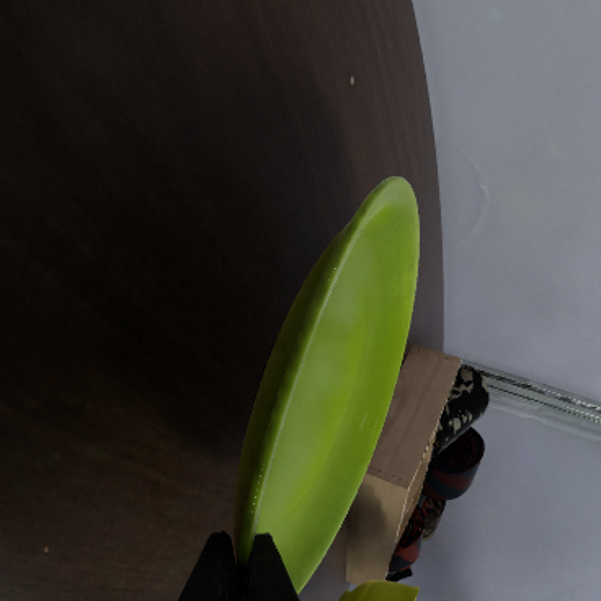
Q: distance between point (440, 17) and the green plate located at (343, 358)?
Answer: ~30.3 cm
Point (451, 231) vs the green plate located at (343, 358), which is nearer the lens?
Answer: The green plate located at (343, 358) is nearer the lens.
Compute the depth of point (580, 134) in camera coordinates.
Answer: 32.2 cm or so.
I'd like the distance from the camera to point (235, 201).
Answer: It's 14.1 cm away.
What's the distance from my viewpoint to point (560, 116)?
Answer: Its depth is about 32.0 cm.
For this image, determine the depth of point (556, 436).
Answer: That's 67.8 cm.
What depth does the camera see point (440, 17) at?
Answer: I'd estimate 29.8 cm.
